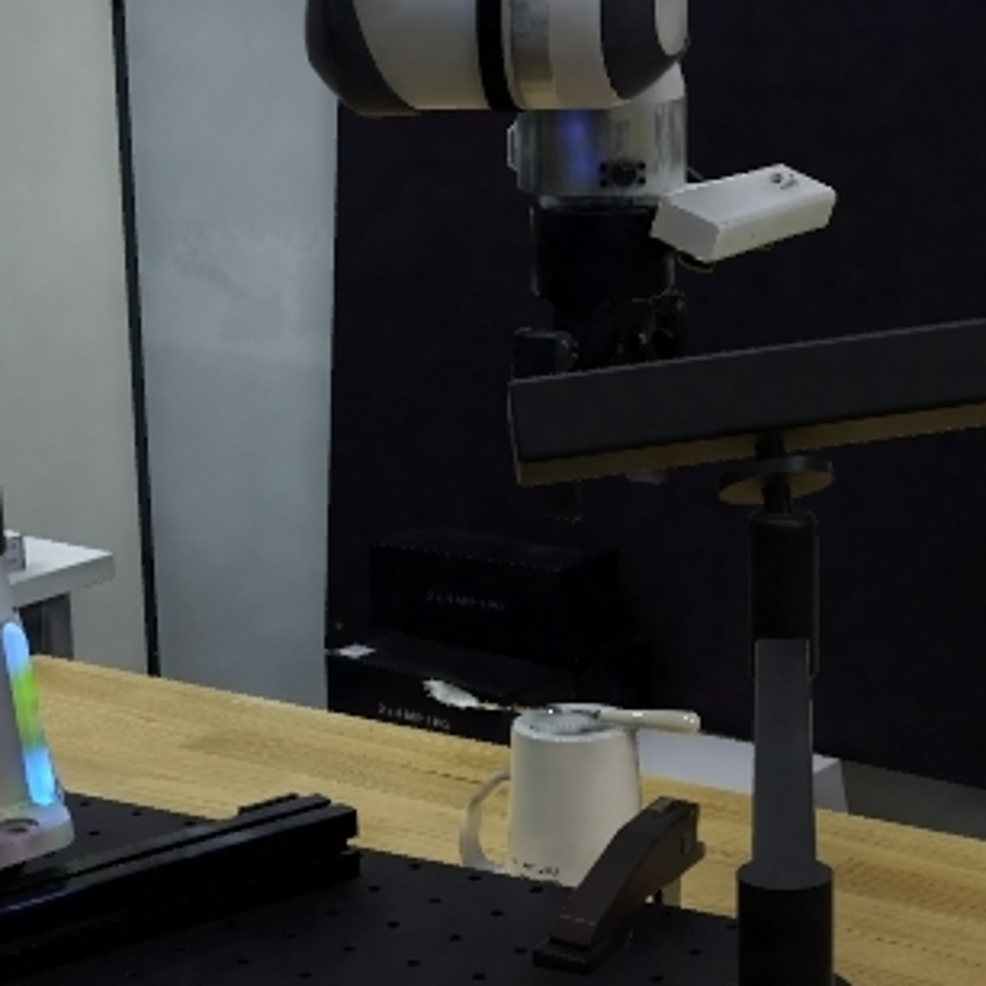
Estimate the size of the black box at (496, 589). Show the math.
Actual size ≈ 22.0 cm
Edges: (369, 571), (619, 607)
Apparent size = √((619 − 369)² + (607 − 571)²) = 253 px
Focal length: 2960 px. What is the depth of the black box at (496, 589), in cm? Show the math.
Depth = focal length × actual size ÷ apparent size = 2960 × 22.0 ÷ 253 = 257.4 cm
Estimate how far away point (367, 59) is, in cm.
143.0
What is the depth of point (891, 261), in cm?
233.3
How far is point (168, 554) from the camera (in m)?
2.93
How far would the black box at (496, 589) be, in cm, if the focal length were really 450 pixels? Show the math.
Depth = focal length × actual size ÷ apparent size = 450 × 22.0 ÷ 253 = 39.1 cm
